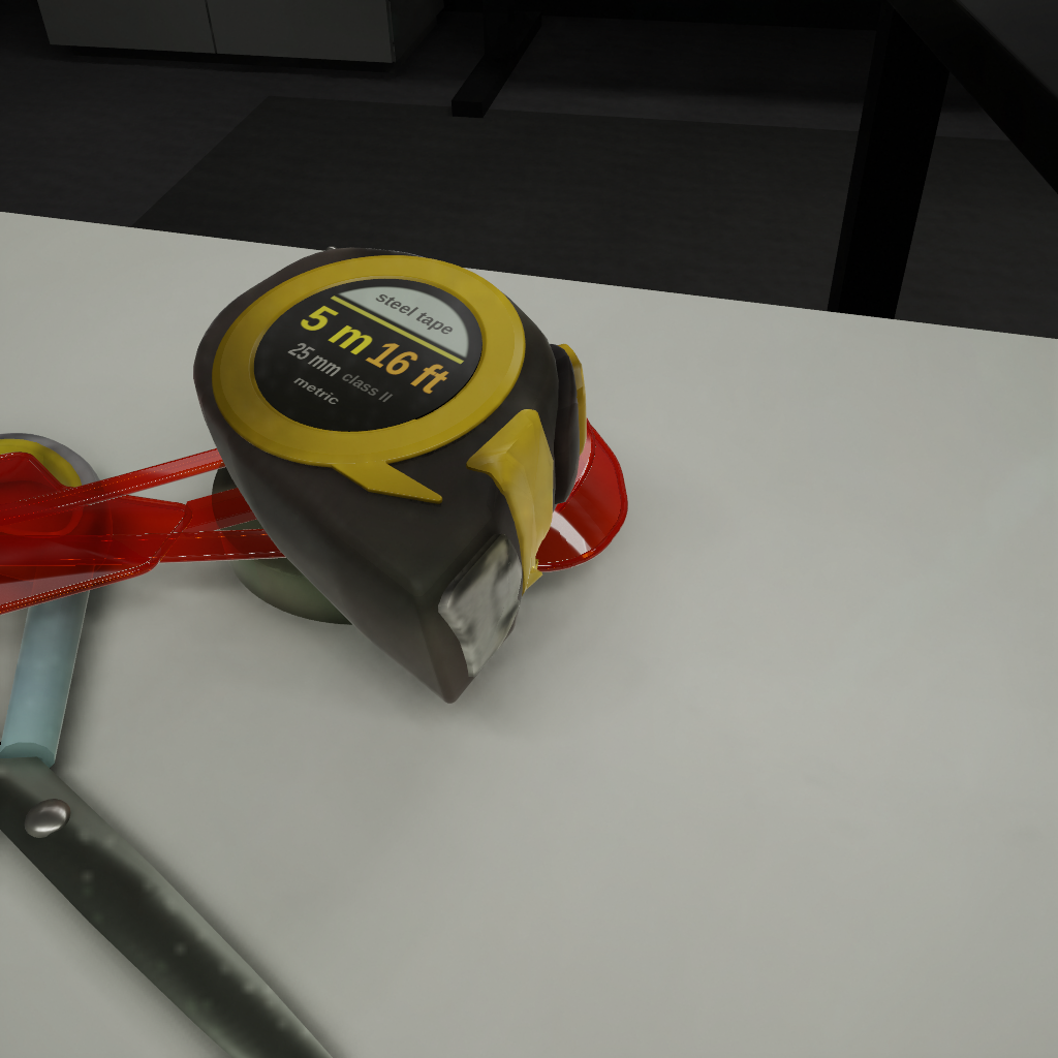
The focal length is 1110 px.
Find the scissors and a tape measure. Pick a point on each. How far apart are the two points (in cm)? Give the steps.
Scissors: pixel (107, 888), depth ≈ 18.8 cm
Tape measure: pixel (336, 408), depth ≈ 19.7 cm
Offset across the image ≈ 9.0 cm
Depth offset = 19.7 - 18.8 = 0.9 cm
Total distance = √(offset across the image² + depth offset²) = √(9.0² + 0.9²) = 9.0 cm
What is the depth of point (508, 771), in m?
0.214
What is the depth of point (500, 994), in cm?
18.1
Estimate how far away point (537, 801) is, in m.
0.209
